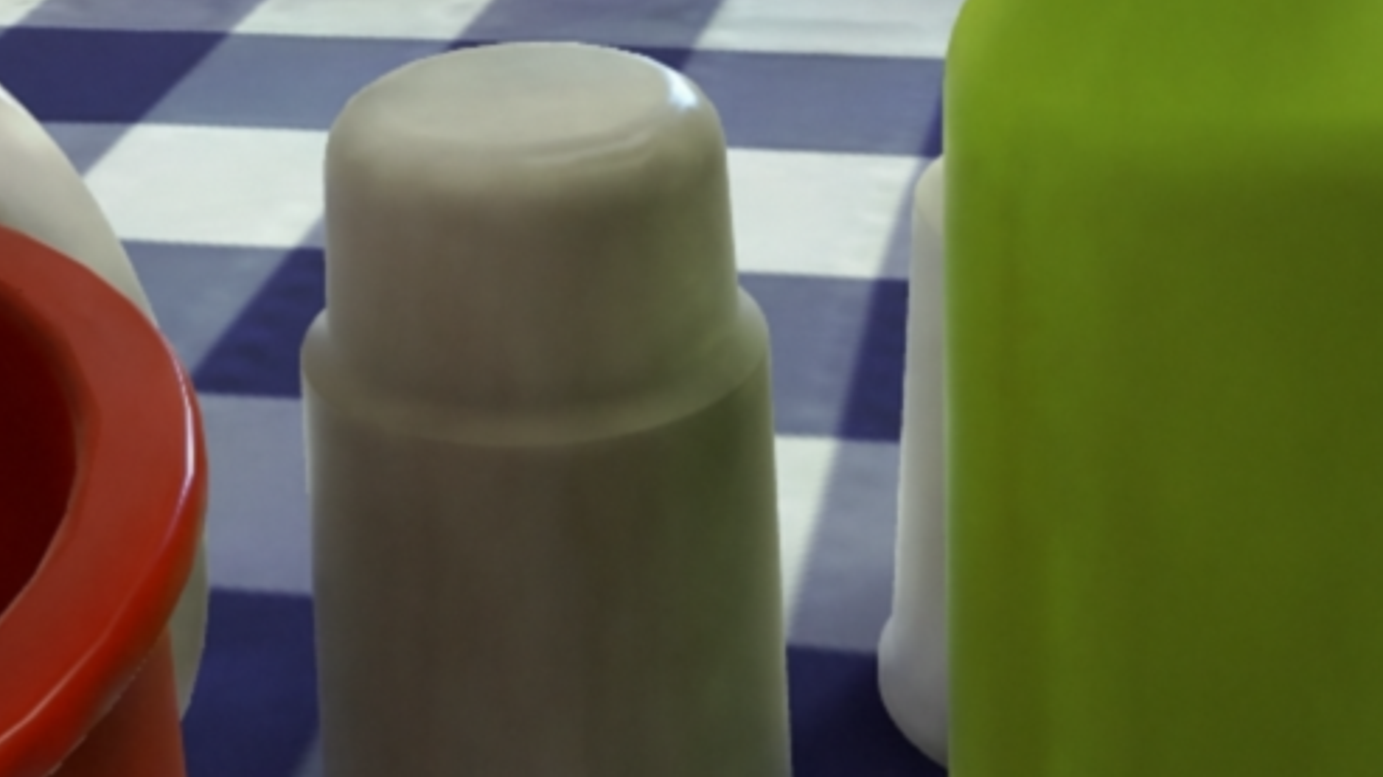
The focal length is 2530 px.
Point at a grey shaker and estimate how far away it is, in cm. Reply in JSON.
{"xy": [483, 520], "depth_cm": 18.8}
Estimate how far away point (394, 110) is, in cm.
18.9
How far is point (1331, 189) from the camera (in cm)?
14.7
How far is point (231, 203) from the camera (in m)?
0.361
